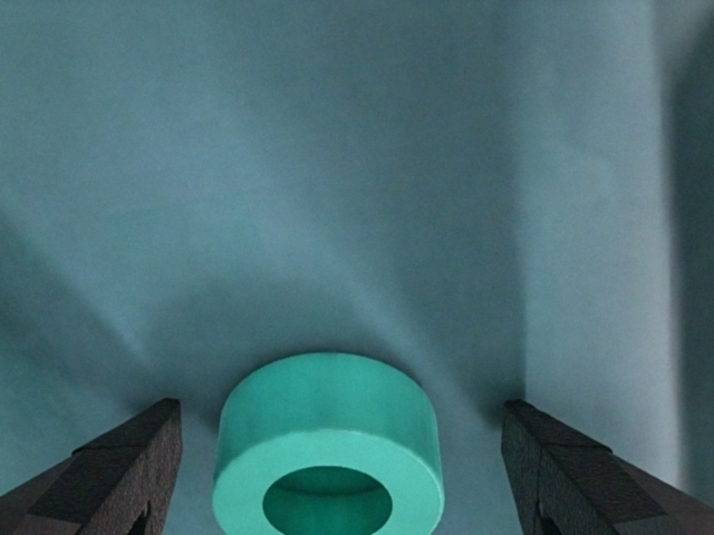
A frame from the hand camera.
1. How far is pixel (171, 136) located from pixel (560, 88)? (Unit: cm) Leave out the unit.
6.0
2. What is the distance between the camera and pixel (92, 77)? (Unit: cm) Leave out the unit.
13.8
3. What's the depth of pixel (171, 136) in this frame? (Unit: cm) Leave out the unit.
14.4
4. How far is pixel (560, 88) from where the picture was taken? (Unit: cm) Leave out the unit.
14.1
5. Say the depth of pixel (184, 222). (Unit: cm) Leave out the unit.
15.5
